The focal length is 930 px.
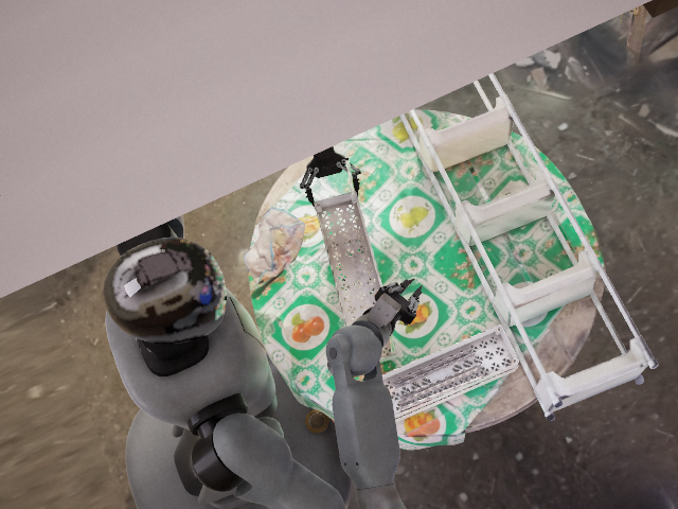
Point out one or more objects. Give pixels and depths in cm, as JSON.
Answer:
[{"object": "large perforated tray", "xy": [351, 262], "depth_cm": 208.5}, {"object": "patterned rag", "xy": [266, 262], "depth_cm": 231.2}]

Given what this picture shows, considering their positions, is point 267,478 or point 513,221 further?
point 513,221

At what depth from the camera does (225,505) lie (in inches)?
91.23

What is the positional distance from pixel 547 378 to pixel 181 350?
2.882 ft

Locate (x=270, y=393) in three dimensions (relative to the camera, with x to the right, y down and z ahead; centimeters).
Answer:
(-13.2, 27.0, 180.2)

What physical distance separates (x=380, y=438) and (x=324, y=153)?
694mm

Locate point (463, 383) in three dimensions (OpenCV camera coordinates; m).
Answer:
(0.284, 0.293, 2.123)

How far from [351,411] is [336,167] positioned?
646mm

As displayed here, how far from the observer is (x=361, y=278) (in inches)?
81.42

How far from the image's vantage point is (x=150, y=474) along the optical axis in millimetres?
2422

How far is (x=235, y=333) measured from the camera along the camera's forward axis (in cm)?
154.4

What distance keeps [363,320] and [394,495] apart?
325 mm

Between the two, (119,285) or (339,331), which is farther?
(339,331)

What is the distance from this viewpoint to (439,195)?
2.35 meters

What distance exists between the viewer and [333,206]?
214.1cm

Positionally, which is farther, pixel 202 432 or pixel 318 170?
pixel 318 170

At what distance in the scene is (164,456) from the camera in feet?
7.99

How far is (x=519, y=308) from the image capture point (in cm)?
208.7
